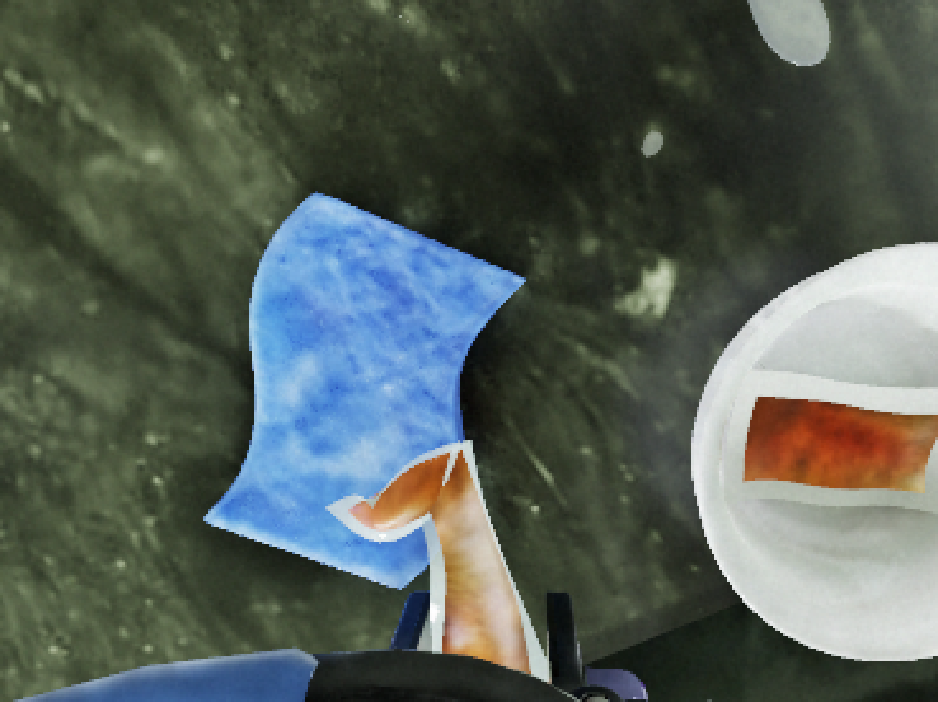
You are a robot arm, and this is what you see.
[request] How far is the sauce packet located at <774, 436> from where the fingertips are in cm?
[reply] Approx. 11.2 centimeters
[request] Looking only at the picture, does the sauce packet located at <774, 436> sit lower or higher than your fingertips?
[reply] Higher
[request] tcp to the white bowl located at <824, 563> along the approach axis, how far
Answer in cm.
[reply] Approx. 4.8 centimeters
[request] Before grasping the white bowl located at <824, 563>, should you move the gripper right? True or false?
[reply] True
